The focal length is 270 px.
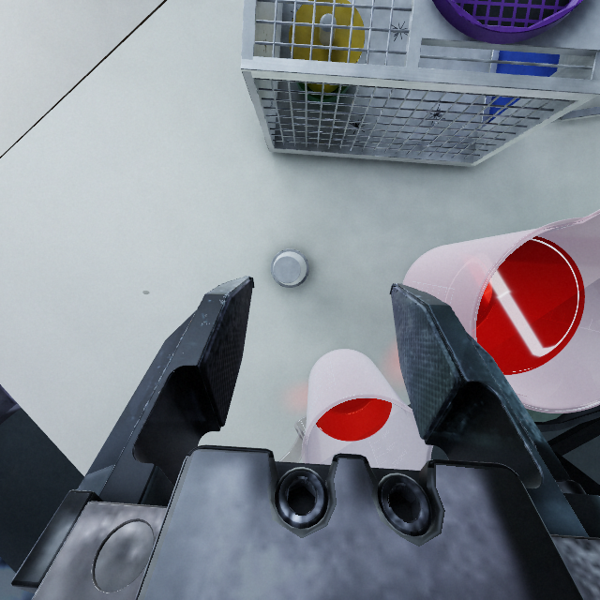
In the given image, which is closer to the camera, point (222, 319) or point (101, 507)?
point (101, 507)

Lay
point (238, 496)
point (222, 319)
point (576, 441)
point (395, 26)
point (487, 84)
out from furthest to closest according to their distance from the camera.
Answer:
1. point (576, 441)
2. point (395, 26)
3. point (487, 84)
4. point (222, 319)
5. point (238, 496)

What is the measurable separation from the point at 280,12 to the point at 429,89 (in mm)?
148

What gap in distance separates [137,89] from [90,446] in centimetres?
33.5

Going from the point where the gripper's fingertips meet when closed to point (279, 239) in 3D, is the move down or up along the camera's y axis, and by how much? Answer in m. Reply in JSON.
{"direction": "up", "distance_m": 0.047}

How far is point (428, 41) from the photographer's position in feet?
0.418

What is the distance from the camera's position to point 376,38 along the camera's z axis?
8.15 inches

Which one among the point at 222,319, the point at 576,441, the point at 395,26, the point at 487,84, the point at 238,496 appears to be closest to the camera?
the point at 238,496

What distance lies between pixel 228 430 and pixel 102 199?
24.2 centimetres

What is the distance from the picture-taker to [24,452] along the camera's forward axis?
45.71 inches

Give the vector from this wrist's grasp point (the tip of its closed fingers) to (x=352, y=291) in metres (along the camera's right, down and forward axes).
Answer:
(0.038, -0.001, 0.139)

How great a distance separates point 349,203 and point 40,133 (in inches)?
10.68

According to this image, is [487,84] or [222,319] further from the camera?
[487,84]

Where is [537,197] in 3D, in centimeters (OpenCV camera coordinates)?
(20.1, -8.7, 23.0)

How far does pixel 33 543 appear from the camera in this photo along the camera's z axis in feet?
4.018

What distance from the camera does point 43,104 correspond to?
230 mm

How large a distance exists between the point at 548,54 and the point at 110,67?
1.028 feet

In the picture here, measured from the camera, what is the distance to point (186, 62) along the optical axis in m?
0.222

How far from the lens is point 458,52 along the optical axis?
0.678 feet

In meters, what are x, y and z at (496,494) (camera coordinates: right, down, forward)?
(0.019, 0.019, 0.027)

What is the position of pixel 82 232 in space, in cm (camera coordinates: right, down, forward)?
(-19.5, -6.1, 24.4)

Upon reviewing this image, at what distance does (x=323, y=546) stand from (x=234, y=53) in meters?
0.301

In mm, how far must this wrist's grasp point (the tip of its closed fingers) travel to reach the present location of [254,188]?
164

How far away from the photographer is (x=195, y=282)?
0.812ft

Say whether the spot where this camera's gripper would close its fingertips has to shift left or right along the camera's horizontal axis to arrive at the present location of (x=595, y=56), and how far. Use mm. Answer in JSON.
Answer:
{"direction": "right", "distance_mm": 127}

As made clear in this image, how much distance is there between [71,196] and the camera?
0.786ft
